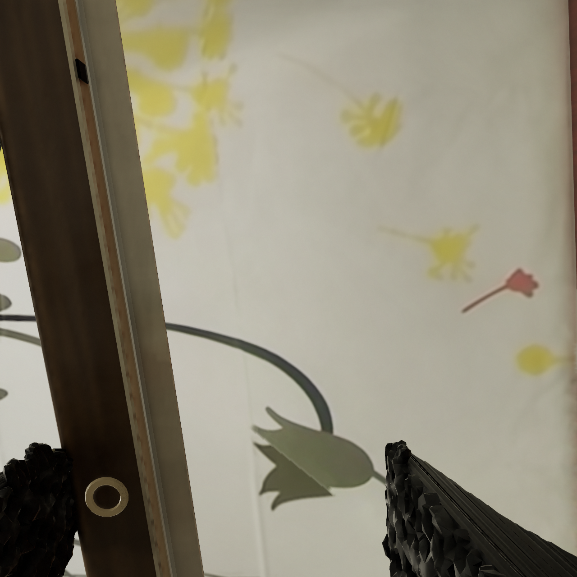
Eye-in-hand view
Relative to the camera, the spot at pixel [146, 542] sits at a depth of 4.0 in.
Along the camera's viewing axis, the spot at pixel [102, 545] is 4.0 in out.
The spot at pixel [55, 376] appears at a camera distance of 3.7 in.
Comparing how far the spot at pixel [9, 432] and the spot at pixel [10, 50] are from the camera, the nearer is the spot at pixel [10, 50].
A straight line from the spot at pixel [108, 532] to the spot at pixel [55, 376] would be 1.2 in long.
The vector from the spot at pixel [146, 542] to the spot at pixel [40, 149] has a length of 2.8 in.
